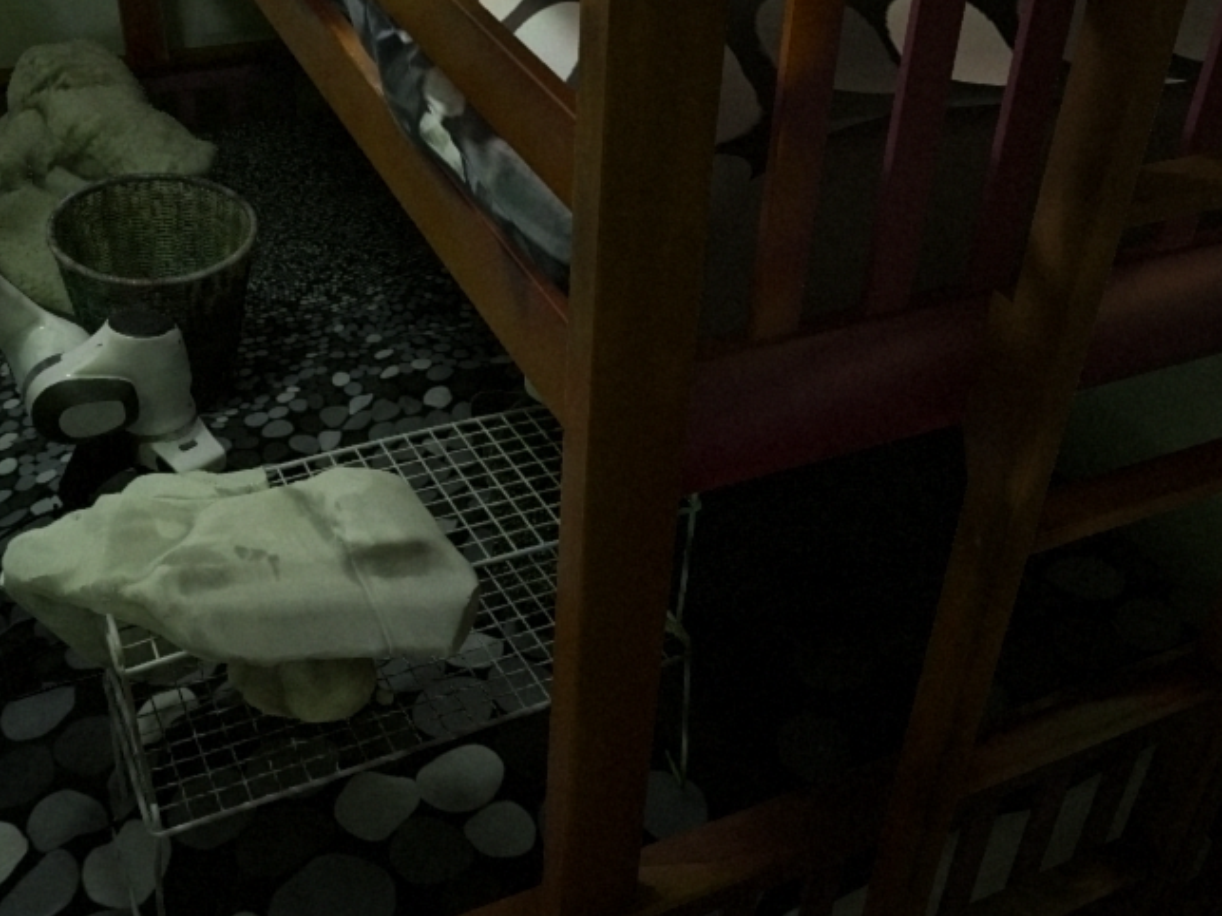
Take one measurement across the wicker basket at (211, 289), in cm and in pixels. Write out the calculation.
Actual size ~ 24.4 cm
Opposite edges: (59, 268), (244, 299)
Apparent size = sqrt((244 - 59)**2 + (299 - 268)**2) = 188 px
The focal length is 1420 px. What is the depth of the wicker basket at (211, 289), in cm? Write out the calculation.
Depth = focal length * actual size / apparent size = 1420 * 24.4 / 188 = 184.3 cm
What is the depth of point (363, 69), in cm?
131.1
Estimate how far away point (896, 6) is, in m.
1.048
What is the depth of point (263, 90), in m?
3.006
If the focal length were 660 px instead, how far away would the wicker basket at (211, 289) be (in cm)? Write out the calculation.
Depth = focal length * actual size / apparent size = 660 * 24.4 / 188 = 85.7 cm
